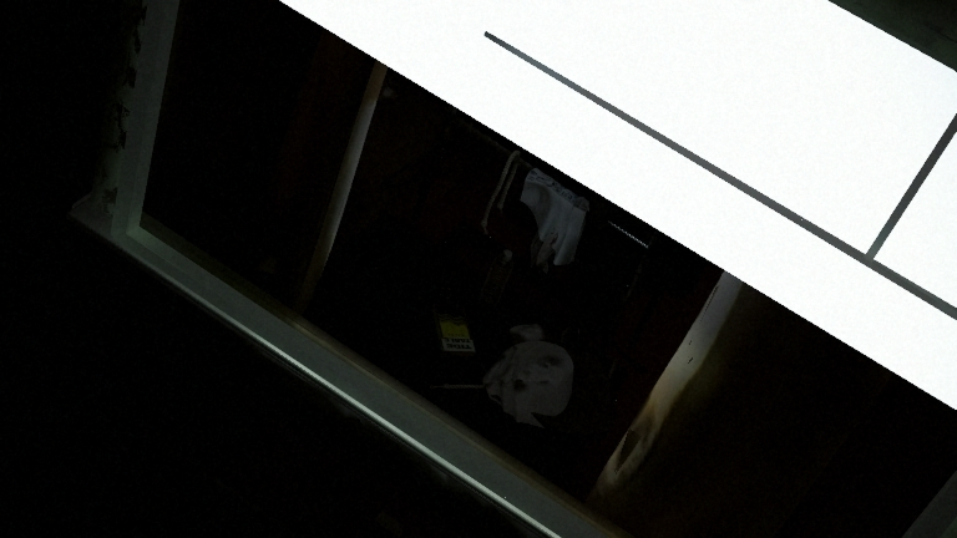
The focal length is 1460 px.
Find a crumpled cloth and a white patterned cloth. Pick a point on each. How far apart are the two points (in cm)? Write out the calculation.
Crumpled cloth: pixel (578, 391), depth ≈ 404.5 cm
White patterned cloth: pixel (562, 226), depth ≈ 408.8 cm
Difference in the image plane ≈ 46.2 cm
Depth difference = 408.8 - 404.5 = 4.3 cm
Straight-line distance = √(difference in the image plane² + depth difference²) = √(46.2² + 4.3²) = 46.4 cm
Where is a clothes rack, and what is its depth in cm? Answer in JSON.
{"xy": [634, 280], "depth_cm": 404.1}
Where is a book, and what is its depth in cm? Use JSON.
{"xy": [450, 333], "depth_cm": 409.4}
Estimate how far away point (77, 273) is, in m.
4.119
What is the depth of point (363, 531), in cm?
411.3
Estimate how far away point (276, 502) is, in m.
4.097
